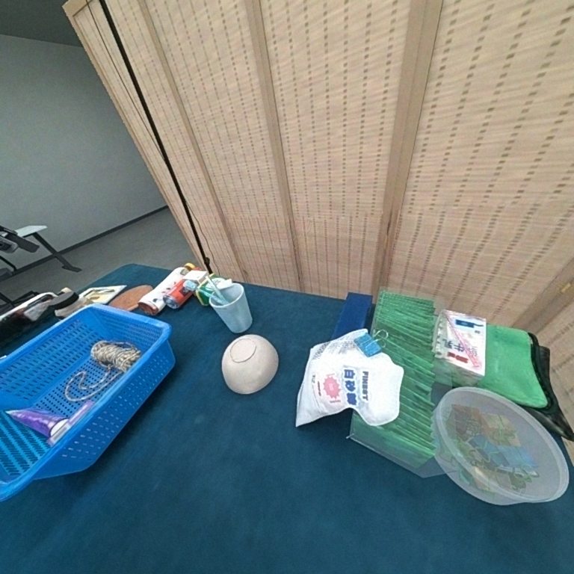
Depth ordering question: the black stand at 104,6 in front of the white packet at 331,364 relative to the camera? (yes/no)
no
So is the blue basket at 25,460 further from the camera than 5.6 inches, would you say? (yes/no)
yes
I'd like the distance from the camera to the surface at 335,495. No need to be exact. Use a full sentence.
The distance from the camera to the surface at 335,495 comes out to 10 inches.
